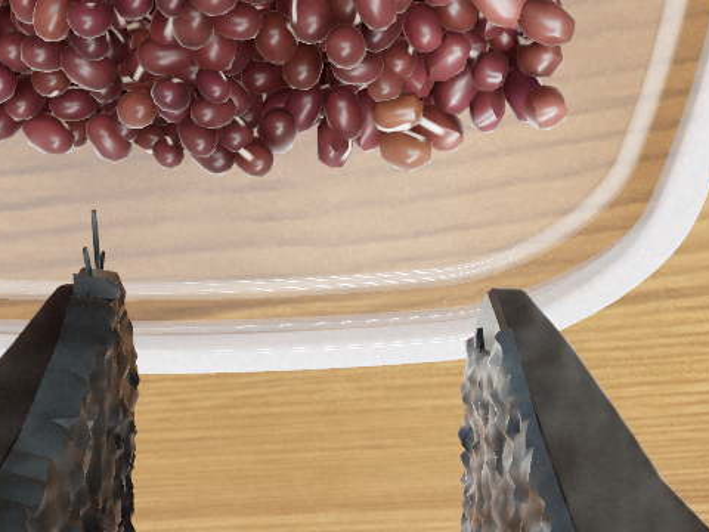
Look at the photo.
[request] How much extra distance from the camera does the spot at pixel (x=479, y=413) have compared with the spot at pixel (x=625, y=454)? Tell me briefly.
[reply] Something like 2.1 cm.
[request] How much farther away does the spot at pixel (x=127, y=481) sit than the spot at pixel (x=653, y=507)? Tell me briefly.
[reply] Close to 2.7 cm.
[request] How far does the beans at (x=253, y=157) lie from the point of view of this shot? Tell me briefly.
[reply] Approximately 17.8 cm.
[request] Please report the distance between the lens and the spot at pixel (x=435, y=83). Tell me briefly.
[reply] Roughly 18.4 cm.
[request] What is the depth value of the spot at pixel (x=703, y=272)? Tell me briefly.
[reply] The camera is 26.9 cm from the spot at pixel (x=703, y=272).
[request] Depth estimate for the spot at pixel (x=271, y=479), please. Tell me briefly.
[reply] Maybe 33.3 cm.
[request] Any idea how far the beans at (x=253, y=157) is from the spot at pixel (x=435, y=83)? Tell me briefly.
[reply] The distance is about 3.3 cm.
